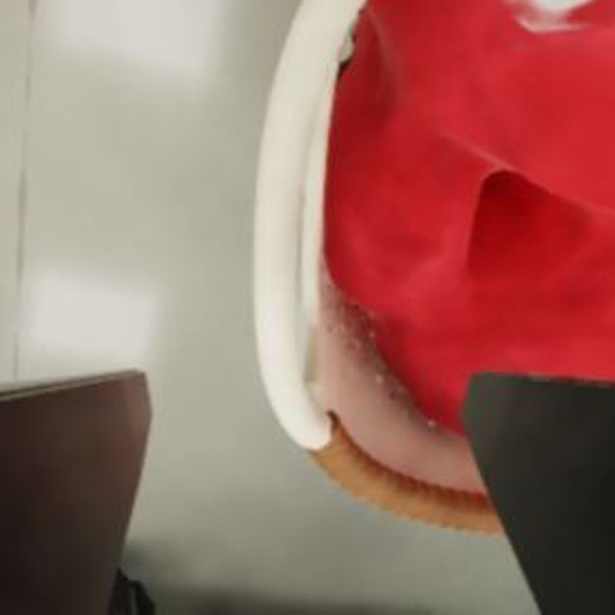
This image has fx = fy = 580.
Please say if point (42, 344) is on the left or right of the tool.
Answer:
Left
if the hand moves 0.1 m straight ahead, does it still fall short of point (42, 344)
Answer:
Yes
